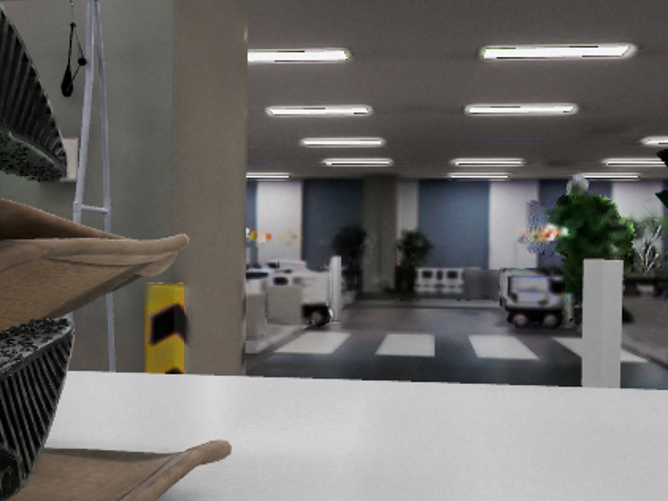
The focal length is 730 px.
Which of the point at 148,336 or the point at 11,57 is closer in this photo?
the point at 11,57

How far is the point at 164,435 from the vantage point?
1.137ft

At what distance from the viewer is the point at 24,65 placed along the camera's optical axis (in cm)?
16.6

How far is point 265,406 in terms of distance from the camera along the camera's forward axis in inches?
16.16

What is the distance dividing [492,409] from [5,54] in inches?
12.82

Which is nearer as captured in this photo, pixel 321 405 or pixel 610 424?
pixel 610 424

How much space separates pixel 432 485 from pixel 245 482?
7.2 cm

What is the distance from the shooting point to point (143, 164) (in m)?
2.11

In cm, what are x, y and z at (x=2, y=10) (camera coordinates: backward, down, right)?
(-15.5, -5.0, -6.9)

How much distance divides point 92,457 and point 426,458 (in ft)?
0.45

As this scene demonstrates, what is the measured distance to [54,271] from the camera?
0.23 metres

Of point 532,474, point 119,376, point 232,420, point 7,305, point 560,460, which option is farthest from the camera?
point 119,376

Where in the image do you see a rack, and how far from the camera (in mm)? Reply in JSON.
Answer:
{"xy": [89, 34], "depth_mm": 1866}

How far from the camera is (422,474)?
0.29 m

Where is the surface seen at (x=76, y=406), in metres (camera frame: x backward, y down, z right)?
(-0.406, 0.087, -0.143)

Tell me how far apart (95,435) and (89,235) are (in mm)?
155

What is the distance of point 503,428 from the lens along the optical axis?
0.36 meters

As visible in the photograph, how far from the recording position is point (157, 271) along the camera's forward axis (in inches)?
10.82
